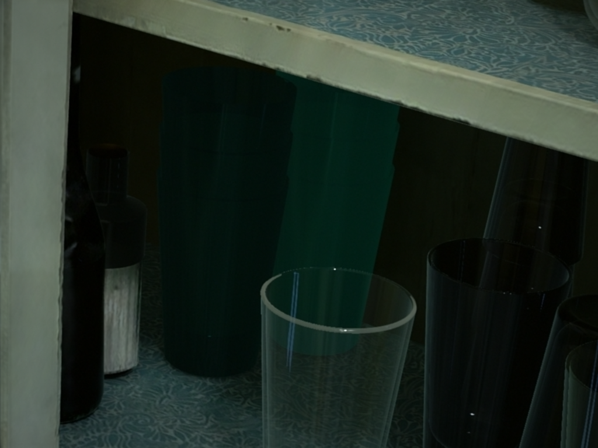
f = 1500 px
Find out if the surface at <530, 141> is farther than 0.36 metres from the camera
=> Yep.
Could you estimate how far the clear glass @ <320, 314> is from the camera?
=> ~0.879 metres.
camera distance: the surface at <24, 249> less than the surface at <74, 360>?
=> Yep.
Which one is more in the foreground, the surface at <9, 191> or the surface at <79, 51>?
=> The surface at <9, 191>.
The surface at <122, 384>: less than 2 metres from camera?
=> Yep.
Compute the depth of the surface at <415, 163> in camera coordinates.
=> ~1.075 metres.
